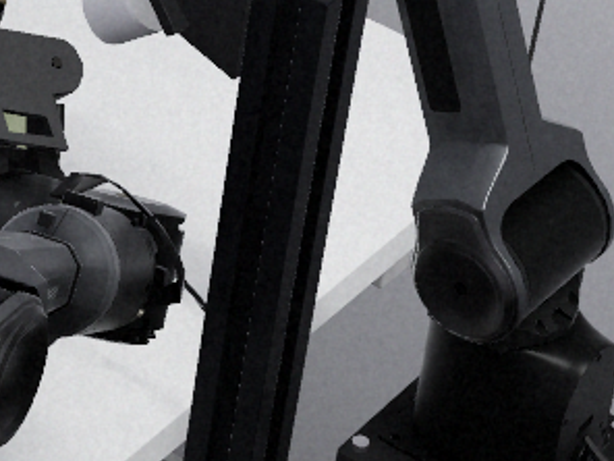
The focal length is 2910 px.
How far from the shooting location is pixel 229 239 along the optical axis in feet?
3.465

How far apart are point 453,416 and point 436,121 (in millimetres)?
157

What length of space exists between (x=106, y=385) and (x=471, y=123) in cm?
26.7

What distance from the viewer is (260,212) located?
3.439ft

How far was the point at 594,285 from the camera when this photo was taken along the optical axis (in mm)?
2153

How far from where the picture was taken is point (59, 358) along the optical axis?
1.522m

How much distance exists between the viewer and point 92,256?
1.223 metres

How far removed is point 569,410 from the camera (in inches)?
55.50

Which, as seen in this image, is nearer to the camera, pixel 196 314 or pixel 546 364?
pixel 546 364

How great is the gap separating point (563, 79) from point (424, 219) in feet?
2.391

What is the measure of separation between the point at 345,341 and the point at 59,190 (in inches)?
42.89

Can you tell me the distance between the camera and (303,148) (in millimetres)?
1016

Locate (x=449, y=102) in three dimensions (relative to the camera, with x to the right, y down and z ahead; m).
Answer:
(0.067, -0.060, 1.368)

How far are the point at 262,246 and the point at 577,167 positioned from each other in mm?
405

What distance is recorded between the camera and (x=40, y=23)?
1.771 m

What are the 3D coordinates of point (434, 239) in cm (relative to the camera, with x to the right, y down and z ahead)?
(6.0, 0.4, 137.6)

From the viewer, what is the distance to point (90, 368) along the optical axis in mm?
1519

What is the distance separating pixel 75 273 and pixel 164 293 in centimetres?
8.3

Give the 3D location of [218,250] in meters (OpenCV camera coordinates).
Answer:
(-0.032, 0.007, 1.062)
